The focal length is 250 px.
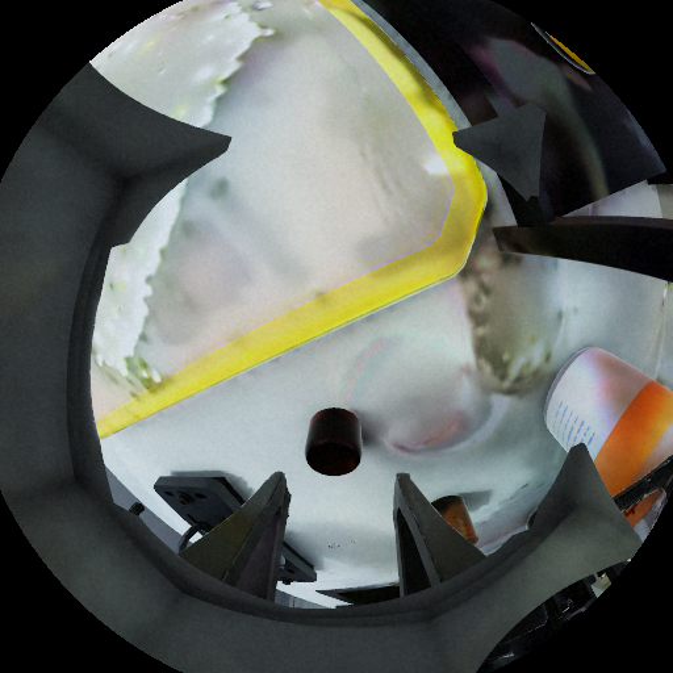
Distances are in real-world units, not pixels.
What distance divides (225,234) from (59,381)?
8.2cm

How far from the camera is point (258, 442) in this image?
0.445 ft

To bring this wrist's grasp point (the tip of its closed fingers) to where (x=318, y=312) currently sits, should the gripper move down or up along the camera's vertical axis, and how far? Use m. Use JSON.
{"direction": "up", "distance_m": 0.069}

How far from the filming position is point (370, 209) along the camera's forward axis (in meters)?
0.076

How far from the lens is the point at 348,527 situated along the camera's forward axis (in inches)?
6.61

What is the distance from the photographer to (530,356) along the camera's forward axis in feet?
0.374

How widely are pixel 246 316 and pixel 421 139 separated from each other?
89mm

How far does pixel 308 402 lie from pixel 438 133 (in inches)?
5.13

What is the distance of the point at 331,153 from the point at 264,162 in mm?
23

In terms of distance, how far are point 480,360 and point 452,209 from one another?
0.253 feet

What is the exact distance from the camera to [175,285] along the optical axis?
85 millimetres

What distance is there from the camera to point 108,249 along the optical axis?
12mm

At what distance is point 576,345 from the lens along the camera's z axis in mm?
111

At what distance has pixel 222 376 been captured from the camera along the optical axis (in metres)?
0.097

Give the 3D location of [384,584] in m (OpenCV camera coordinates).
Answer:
(0.067, 0.348, 0.232)

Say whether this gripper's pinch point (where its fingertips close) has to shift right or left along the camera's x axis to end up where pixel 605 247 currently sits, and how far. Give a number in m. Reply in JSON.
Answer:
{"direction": "right", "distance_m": 0.070}

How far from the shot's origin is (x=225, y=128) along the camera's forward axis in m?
0.065

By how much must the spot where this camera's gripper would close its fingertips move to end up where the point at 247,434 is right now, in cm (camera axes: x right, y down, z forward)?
(-5.3, -0.4, 4.2)

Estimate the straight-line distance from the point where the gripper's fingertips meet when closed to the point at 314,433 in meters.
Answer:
0.027

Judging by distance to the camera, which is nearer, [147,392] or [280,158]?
[280,158]

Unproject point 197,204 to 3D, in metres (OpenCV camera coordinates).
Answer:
(-0.051, -0.048, 0.075)

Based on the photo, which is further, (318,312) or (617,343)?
(617,343)

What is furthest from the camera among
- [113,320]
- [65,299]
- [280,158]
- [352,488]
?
[352,488]

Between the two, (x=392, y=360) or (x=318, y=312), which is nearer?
(x=318, y=312)

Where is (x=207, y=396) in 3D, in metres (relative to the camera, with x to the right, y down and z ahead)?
(-0.072, 0.033, 0.126)

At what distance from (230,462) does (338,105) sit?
0.194 meters

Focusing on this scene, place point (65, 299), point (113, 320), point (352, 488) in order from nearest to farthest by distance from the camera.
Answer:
point (65, 299) < point (113, 320) < point (352, 488)
